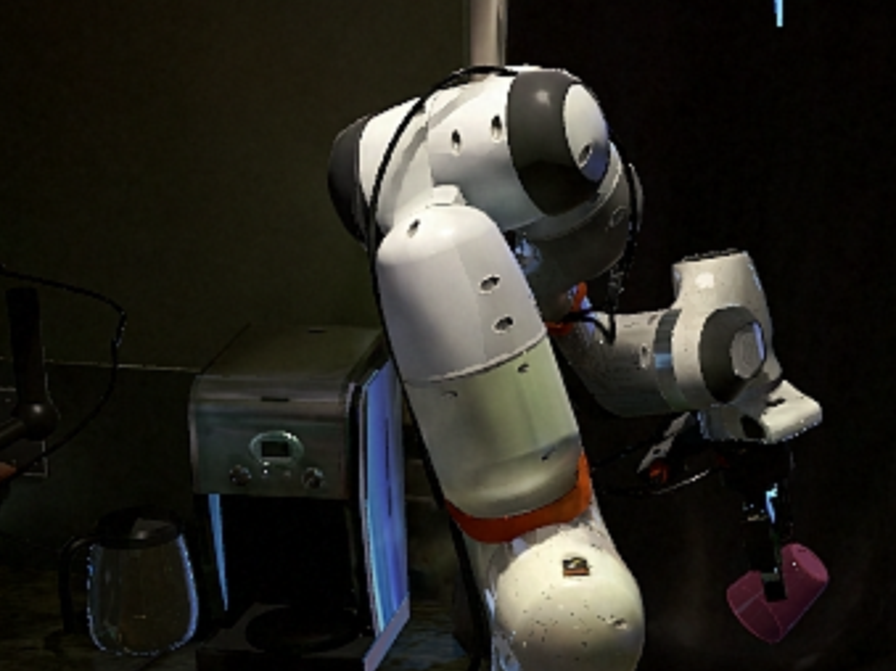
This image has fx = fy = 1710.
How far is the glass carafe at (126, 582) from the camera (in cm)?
202.6
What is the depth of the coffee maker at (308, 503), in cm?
211.7
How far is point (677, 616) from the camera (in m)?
1.965
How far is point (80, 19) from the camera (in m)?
2.063
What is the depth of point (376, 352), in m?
1.979
